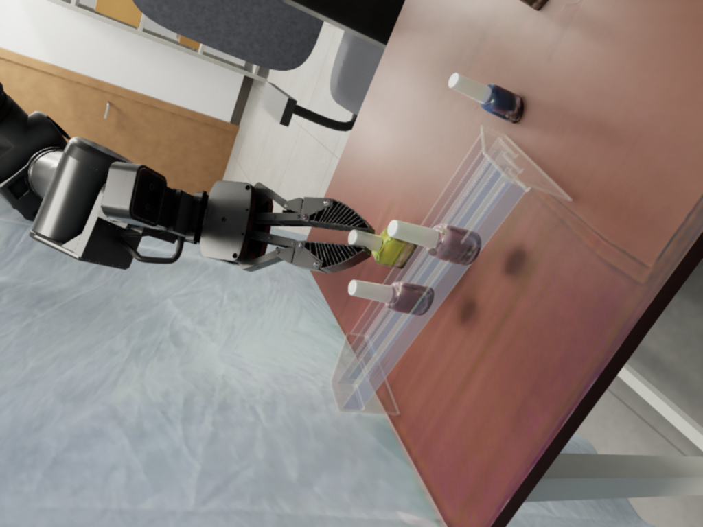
[request] How far does the mauve nail polish bottle at column 445, row 248 lie from the point of view of this shot?
[reply] 45.7 cm
[request] How far apart are the mauve nail polish bottle at column 445, row 248 and point column 593, row 224 in real space, point to point?
[reply] 12.5 cm
[request] Point column 593, row 224 — depth?
[reply] 44.4 cm
[request] I'd like the distance from the camera to the dark blue nail polish bottle at column 511, row 106.
[reply] 53.1 cm
[request] Camera-to-point column 590, row 324 range?
[reply] 42.9 cm
[request] What's the camera's distance to point column 414, row 122?
[reply] 72.0 cm
